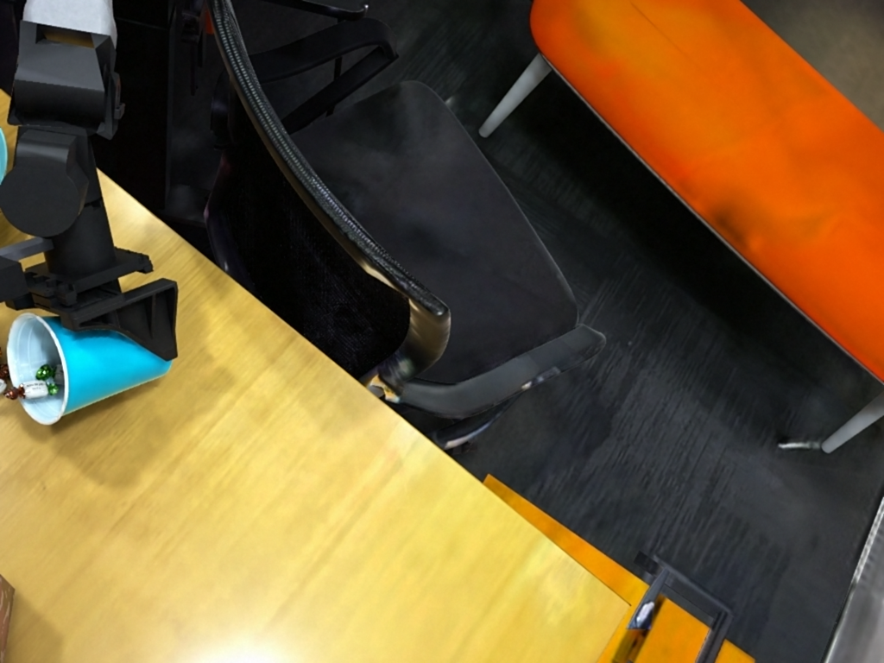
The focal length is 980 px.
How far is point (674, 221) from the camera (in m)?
2.155
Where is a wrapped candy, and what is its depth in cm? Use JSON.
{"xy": [24, 388], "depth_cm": 84.8}
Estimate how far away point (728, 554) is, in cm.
189.6
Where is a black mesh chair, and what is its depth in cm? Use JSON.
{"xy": [432, 236], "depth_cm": 143.3}
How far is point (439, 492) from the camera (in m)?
1.012
